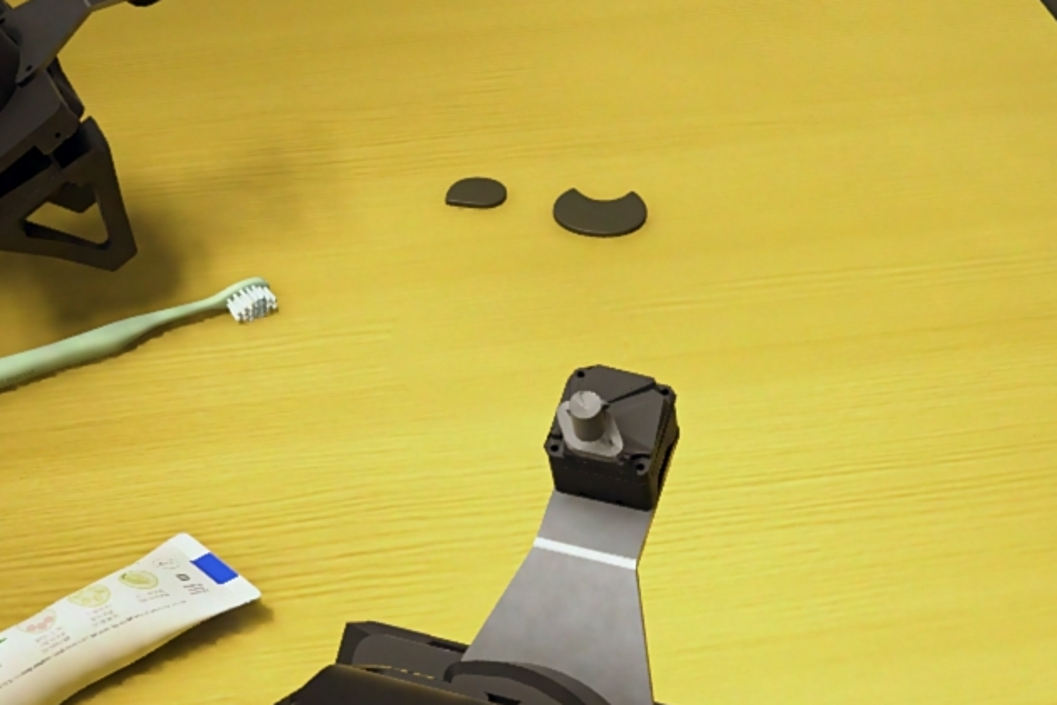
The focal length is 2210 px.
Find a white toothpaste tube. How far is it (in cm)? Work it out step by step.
Pixel: (195, 586)
Edges: (29, 617), (70, 694)
Apparent size = √((70 − 29)² + (694 − 617)²) = 87 px
Actual size ≈ 3.2 cm
Depth = focal length × actual size ÷ apparent size = 2210 × 3.2 ÷ 87 = 81.3 cm
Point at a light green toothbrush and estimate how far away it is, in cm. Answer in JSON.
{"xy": [255, 299], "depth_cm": 98.2}
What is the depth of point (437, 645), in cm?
53.8
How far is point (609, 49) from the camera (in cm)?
118.2
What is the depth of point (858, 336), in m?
0.984
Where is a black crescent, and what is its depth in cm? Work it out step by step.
Pixel: (598, 217)
Edges: (552, 211), (647, 216)
Apparent size = √((647 − 552)² + (216 − 211)²) = 95 px
Actual size ≈ 4.5 cm
Depth = focal length × actual size ÷ apparent size = 2210 × 4.5 ÷ 95 = 104.7 cm
